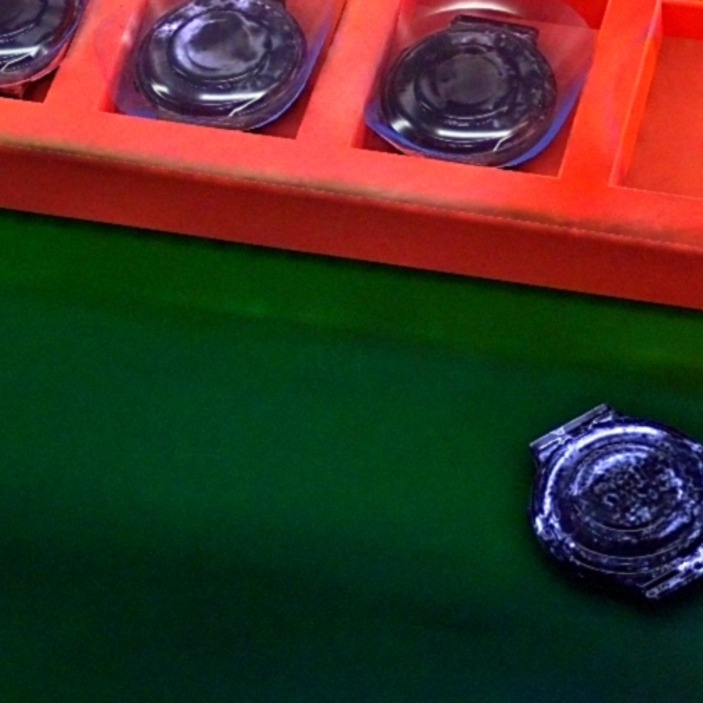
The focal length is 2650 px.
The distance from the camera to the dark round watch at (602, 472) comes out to 65 centimetres.
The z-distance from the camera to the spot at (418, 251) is 70 centimetres.
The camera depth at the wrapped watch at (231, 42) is 72 centimetres.
